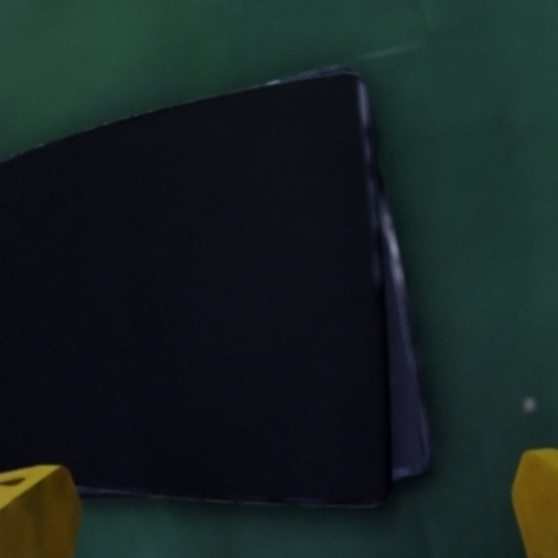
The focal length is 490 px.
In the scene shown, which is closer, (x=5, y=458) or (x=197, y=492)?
(x=197, y=492)

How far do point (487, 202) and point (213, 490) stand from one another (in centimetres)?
14.4

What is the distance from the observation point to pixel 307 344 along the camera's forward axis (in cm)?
16.1

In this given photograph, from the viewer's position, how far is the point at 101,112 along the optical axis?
0.737ft

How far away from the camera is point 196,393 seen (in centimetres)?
16.9

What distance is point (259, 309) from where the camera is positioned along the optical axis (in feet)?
0.547

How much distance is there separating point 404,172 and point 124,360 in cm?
12.7

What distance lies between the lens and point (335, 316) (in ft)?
0.523

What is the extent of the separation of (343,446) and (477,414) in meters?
0.050

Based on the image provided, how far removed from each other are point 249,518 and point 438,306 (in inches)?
4.30

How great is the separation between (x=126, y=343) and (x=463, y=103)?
0.159 metres

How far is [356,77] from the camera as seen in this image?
170 mm

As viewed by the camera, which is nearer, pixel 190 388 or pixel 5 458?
pixel 190 388

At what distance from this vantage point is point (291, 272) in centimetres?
16.6

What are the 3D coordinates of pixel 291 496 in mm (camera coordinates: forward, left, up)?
(154, -4, -73)

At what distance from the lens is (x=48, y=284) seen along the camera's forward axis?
0.195m

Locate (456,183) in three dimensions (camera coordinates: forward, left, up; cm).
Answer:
(17.3, -6.5, 3.7)

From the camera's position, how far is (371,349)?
0.507 feet

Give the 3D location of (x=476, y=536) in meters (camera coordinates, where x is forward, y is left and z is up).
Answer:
(0.152, -0.072, -0.092)

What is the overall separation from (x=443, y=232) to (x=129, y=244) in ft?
0.388

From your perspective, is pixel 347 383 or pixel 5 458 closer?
pixel 347 383
